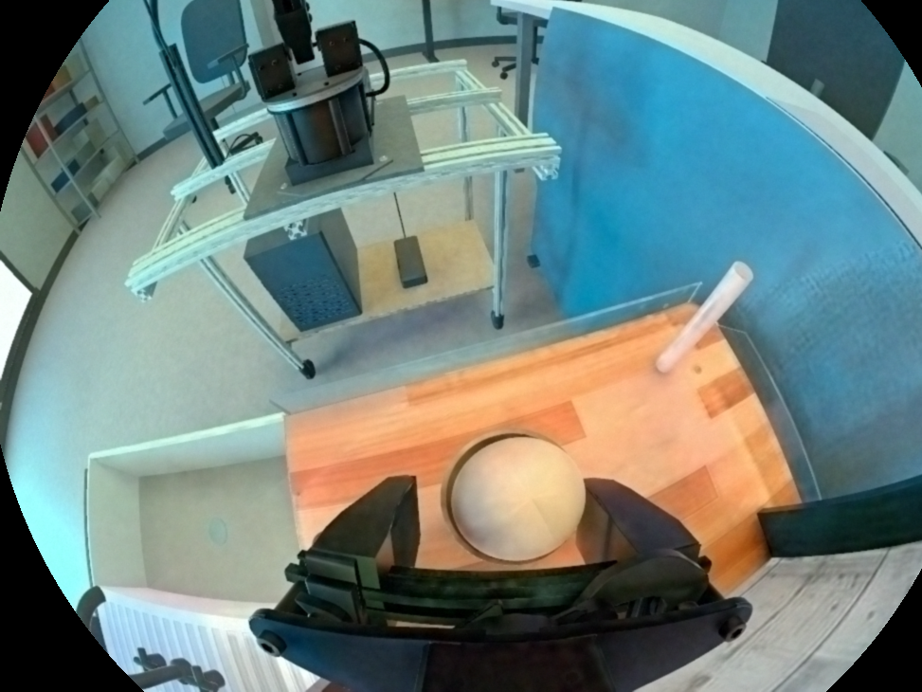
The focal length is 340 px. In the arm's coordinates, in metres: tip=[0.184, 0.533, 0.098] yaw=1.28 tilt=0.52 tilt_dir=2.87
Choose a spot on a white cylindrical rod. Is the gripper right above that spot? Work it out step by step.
White cylindrical rod: at (727, 296)
Spot straight below the gripper: (498, 514)
Gap right in the picture ≈ 0.140 m
Gap up in the picture ≈ 0.102 m
Picture right, in the arm's axes = (cos(yaw), sin(yaw)) = (cos(1.28), sin(1.28)) = (0.287, 0.958)
Picture up, in the arm's axes = (-sin(yaw), cos(yaw)) = (-0.958, 0.287)
Move = gap right × picture right + gap up × picture up = 0.140 × (0.287, 0.958) + 0.102 × (-0.958, 0.287) = (-0.058, 0.163) m
New position = tip + move = (0.184, 0.533) + (-0.058, 0.163) = (0.126, 0.696) m
Distance to move = √((-0.058)² + 0.163²) = 0.173 m
Lined up (within 0.02 m)? 0.173 ≥ 0.02, so no
